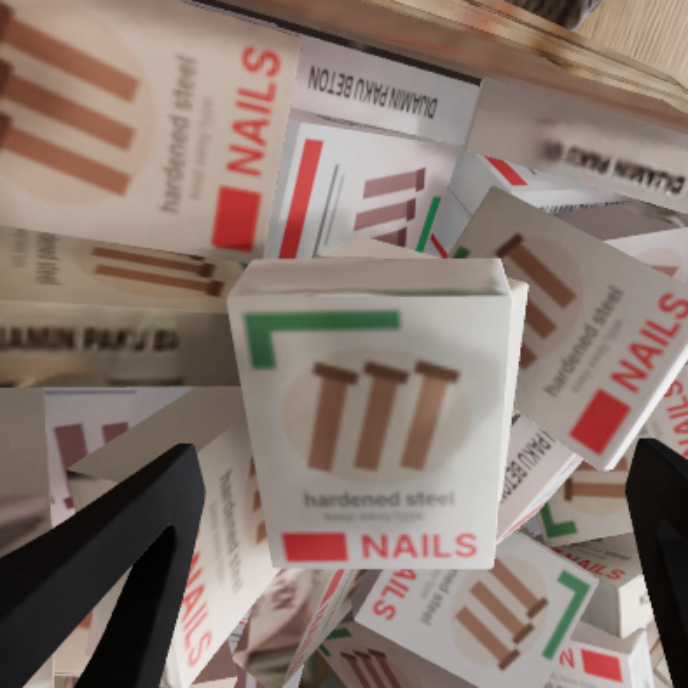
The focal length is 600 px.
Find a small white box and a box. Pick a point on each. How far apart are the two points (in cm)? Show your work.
Small white box: at (334, 385), depth ≈ 15.3 cm
Box: at (96, 72), depth ≈ 15.3 cm
Difference in the image plane ≈ 10.0 cm
Depth difference = 15.3 − 15.3 = 0.0 cm
Straight-line distance = √(difference in the image plane² + depth difference²) = √(10.0² + 0.0²) = 10.0 cm
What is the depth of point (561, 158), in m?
0.213
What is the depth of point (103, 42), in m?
0.151
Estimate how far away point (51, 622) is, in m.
0.071
